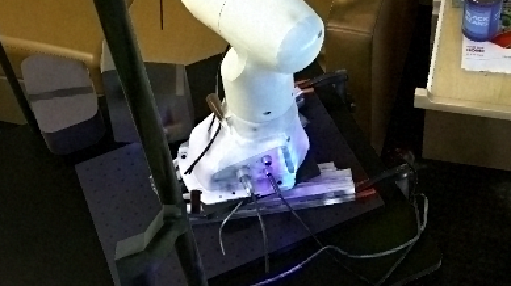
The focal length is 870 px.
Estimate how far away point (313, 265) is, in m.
1.414
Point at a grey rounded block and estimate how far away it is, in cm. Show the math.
Location: (53, 97)
Opposite edges: (33, 110), (94, 90)
Size in pixels = √((94 − 33)² + (110 − 90)²) = 64 px
Actual size ≈ 11.3 cm
Depth = focal length × actual size / size in pixels = 870 × 11.3 / 64 = 153.6 cm
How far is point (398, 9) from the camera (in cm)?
218.9
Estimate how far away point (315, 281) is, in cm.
139.5
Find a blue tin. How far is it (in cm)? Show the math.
Location: (480, 15)
Opposite edges: (463, 7), (500, 11)
Size in pixels = √((500 − 463)² + (11 − 7)²) = 37 px
Actual size ≈ 7.1 cm
Depth = focal length × actual size / size in pixels = 870 × 7.1 / 37 = 166.9 cm
